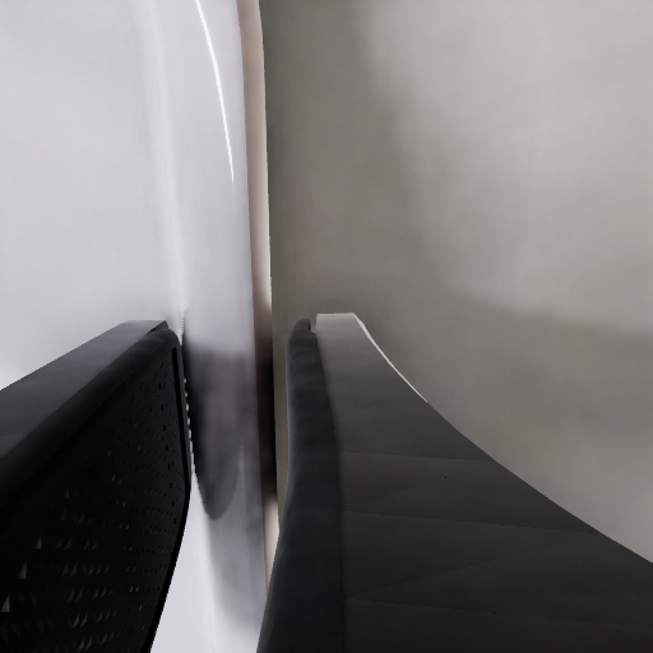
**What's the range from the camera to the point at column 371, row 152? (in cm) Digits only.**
8.0

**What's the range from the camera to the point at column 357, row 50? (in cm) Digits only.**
7.6

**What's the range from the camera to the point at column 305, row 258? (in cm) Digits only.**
8.9

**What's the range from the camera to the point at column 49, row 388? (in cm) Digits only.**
5.0

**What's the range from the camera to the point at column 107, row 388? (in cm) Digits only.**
5.1

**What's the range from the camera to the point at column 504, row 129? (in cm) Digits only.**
7.4

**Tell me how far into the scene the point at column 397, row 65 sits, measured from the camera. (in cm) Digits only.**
7.5

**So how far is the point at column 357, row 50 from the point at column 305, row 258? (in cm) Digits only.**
2.7

